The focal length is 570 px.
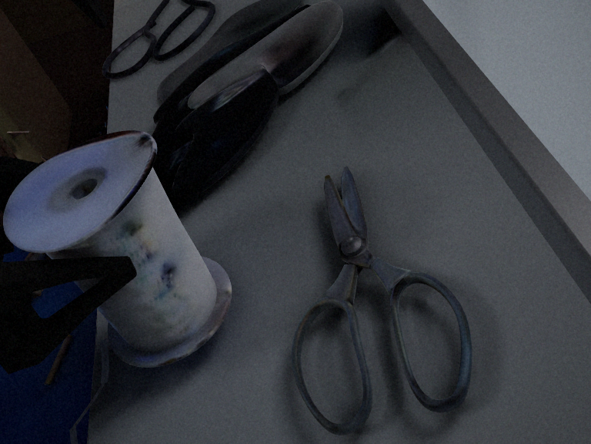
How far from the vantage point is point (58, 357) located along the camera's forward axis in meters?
0.73

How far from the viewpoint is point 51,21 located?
6.335ft

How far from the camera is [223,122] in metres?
0.52

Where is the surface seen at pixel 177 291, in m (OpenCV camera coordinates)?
(-0.074, 0.043, 0.357)

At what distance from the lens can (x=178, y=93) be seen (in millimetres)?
602

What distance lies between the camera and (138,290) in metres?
0.34

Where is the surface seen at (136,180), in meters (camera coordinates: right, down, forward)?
(-0.085, -0.022, 0.306)

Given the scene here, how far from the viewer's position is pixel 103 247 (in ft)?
1.02

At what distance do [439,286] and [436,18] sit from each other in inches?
10.86

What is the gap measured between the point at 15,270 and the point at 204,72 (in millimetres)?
373

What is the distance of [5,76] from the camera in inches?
37.34

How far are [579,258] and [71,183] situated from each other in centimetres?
29.4

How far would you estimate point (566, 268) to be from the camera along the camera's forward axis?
13.61 inches

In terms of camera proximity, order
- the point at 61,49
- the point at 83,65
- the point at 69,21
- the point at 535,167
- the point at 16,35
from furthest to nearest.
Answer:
the point at 69,21 → the point at 61,49 → the point at 83,65 → the point at 16,35 → the point at 535,167

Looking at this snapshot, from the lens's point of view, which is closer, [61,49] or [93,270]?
[93,270]

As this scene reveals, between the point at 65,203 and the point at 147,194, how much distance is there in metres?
0.05

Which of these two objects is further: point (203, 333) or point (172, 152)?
point (172, 152)
